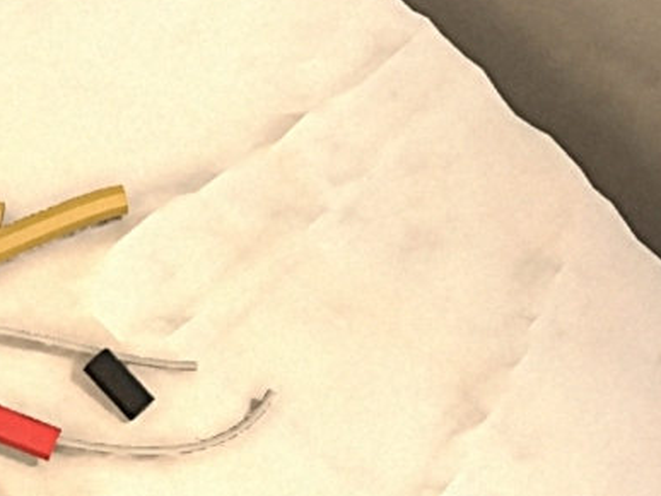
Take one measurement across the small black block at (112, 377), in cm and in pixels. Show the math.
Physical size ≈ 3.0 cm
Edges: (92, 357), (145, 410)
Size in pixels = √((145 − 92)² + (410 − 357)²) = 75 px
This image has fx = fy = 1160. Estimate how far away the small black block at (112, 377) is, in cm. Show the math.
Distance from the camera = focal length × physical size / size in pixels = 1160 × 3.0 / 75 = 46.4 cm
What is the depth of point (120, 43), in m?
0.553
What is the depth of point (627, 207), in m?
0.643
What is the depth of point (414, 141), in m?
0.557
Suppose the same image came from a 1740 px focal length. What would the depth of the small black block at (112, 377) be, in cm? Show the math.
Distance from the camera = focal length × physical size / size in pixels = 1740 × 3.0 / 75 = 69.6 cm
